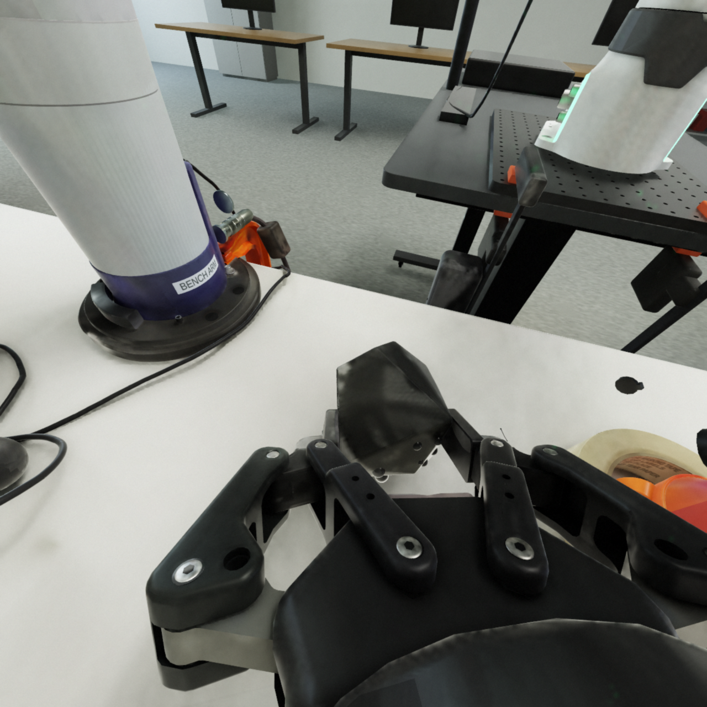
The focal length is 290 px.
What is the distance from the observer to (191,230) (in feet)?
0.747

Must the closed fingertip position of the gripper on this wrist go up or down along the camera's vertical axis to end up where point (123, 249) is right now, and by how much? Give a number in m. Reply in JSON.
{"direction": "up", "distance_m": 0.113}

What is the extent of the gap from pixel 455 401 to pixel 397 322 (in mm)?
98

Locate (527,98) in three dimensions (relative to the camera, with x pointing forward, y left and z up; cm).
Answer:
(82.5, -49.5, 72.6)

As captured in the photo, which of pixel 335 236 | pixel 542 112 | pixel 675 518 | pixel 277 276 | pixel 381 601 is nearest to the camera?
pixel 381 601

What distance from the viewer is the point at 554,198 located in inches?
14.50

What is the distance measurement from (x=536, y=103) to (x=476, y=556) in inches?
44.29

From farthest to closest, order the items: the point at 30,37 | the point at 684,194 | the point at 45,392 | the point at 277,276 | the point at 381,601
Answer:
the point at 684,194 → the point at 277,276 → the point at 45,392 → the point at 30,37 → the point at 381,601

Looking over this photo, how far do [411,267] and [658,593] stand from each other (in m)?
1.780

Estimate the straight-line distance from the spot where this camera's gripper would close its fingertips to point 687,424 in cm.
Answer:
26.5

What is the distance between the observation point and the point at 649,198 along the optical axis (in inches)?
14.79

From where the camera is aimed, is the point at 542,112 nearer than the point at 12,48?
No

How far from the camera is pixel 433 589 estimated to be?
6.3 centimetres

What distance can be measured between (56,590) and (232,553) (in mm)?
171

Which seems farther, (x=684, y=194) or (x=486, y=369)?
(x=684, y=194)

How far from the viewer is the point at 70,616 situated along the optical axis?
147 millimetres

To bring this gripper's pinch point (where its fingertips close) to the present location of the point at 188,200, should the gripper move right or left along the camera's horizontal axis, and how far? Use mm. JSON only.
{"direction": "left", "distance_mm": 145}

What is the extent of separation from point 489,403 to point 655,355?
175.2cm

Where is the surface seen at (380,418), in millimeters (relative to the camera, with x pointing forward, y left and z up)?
(149, -14, -34)

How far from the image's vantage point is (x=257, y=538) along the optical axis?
0.299 ft

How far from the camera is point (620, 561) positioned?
0.294 ft

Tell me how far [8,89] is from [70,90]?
0.025 meters

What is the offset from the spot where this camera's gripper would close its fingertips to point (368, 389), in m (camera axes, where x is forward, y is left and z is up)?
(-0.013, 0.013, 0.020)

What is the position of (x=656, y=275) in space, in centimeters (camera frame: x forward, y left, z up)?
(39.6, -41.4, 10.6)

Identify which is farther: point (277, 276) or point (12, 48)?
point (277, 276)

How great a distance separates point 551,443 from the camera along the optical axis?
0.221 m

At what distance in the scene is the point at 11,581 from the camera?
0.505ft
